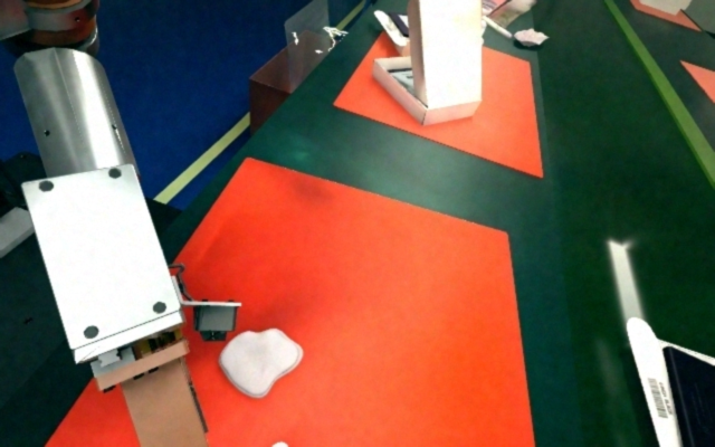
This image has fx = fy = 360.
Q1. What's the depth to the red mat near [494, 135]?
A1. About 65 cm.

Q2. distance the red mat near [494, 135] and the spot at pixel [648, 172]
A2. Just about 32 cm.

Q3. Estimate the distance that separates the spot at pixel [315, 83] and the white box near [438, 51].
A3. It comes to 22 cm.

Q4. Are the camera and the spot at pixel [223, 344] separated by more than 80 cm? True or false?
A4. False

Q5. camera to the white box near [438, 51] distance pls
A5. Roughly 59 cm from the viewpoint.

